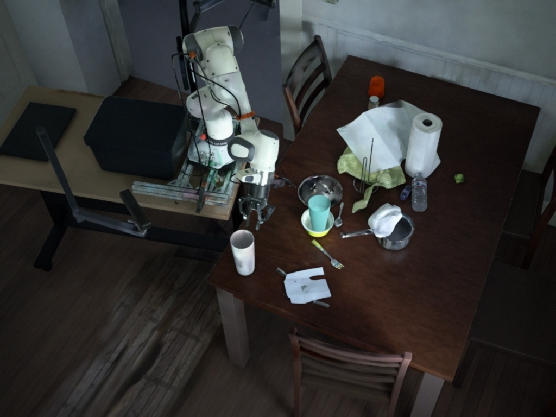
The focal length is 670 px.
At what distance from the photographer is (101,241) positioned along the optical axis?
12.145 ft

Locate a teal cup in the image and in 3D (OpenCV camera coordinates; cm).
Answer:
(316, 214), at (15.0, 2.4, 262.7)

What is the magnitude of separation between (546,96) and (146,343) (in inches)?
88.31

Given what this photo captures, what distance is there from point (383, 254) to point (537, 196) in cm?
102.1

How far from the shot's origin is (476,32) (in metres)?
3.040

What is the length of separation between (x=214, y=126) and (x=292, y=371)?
4.074ft

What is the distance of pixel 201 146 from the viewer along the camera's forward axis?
2880 mm

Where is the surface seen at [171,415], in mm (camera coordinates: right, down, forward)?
(-489, 947, 3072)

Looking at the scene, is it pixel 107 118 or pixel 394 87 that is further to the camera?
pixel 394 87

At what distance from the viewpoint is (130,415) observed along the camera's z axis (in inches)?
121.08

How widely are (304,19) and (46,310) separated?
1986 millimetres

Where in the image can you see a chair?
[336, 356]

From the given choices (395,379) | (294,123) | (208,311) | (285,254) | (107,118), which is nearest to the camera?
(395,379)

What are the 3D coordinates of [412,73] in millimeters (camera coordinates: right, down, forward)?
(672, -678, 3352)

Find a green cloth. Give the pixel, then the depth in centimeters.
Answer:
(394,179), 289.0 centimeters

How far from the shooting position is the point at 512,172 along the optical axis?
292.4 centimetres

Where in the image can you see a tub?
[156, 134]

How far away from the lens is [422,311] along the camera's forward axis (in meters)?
2.512

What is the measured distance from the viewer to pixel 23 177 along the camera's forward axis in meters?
2.948

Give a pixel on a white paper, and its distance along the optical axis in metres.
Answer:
(389, 126), 2.985 metres

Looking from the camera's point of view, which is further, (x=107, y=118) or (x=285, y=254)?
(x=107, y=118)

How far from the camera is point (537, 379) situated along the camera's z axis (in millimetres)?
3130
